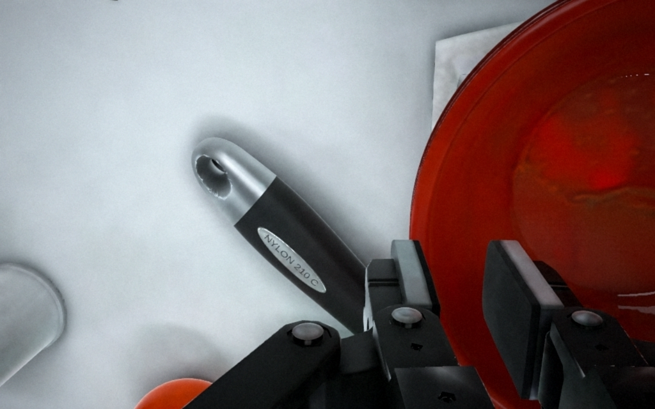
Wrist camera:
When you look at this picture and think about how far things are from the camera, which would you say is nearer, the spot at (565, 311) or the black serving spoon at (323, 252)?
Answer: The spot at (565, 311)
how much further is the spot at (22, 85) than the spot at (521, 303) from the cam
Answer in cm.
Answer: Roughly 14.7 cm
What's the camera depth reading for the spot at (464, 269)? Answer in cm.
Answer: Roughly 24.5 cm
